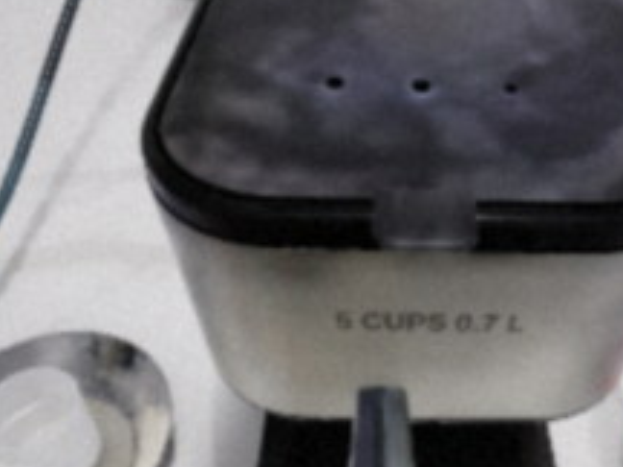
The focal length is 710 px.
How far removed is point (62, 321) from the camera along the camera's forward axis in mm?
469

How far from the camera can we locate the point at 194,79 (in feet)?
0.609

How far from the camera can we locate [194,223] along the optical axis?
0.160 m

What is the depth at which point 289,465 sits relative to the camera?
33.6 cm

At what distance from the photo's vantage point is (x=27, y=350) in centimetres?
42.2

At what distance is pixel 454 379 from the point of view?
189 millimetres

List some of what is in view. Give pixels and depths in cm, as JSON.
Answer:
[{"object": "small translucent cup", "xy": [15, 433], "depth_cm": 39.6}]

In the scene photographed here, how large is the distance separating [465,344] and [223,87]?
0.089 meters

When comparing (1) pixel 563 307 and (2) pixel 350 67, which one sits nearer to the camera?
(1) pixel 563 307

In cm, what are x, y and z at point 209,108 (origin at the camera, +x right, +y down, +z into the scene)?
(-2.4, -3.0, 17.6)

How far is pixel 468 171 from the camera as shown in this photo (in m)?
0.153

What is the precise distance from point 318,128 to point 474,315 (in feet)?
0.190

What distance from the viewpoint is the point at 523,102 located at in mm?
170

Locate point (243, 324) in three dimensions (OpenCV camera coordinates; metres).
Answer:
(-0.016, 0.023, 0.181)

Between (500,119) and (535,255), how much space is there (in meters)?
0.036

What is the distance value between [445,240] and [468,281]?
0.023m
